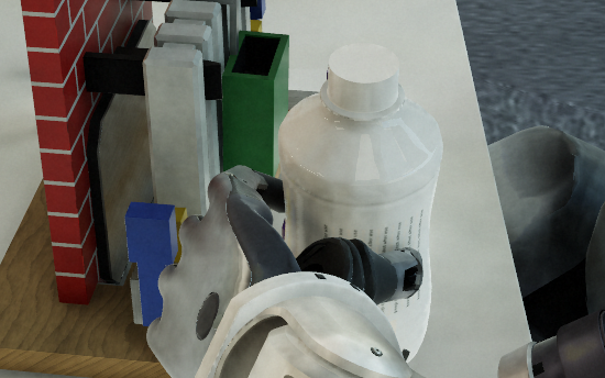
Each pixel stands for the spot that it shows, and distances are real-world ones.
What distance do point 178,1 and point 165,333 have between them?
0.656 ft

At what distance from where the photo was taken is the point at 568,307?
0.950 meters

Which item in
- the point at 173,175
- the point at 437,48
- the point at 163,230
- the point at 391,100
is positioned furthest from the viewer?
the point at 437,48

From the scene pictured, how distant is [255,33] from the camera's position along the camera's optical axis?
2.668ft

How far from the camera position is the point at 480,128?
942 millimetres

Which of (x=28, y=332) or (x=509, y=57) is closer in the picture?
(x=28, y=332)

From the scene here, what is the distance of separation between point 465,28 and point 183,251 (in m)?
1.913

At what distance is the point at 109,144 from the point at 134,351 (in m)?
0.095

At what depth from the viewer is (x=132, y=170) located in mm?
838

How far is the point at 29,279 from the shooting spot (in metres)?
0.816

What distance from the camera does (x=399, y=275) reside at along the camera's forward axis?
0.640m

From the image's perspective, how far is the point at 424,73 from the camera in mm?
989

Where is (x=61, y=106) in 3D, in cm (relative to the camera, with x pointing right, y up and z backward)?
(-10.3, 3.5, -73.7)

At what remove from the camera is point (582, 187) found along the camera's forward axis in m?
0.922

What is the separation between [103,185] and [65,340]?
0.236 ft

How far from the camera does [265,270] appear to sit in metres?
0.587

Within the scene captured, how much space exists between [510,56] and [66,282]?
67.81 inches

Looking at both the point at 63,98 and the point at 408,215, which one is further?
the point at 63,98

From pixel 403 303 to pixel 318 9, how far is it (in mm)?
391

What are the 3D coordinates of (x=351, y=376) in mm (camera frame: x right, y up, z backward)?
(15, -56, -515)

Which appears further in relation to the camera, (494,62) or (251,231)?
(494,62)

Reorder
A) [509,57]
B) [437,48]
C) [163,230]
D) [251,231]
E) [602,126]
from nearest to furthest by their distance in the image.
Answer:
[251,231], [163,230], [437,48], [602,126], [509,57]

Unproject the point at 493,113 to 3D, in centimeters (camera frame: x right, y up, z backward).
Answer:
(25.7, 10.2, -233.2)
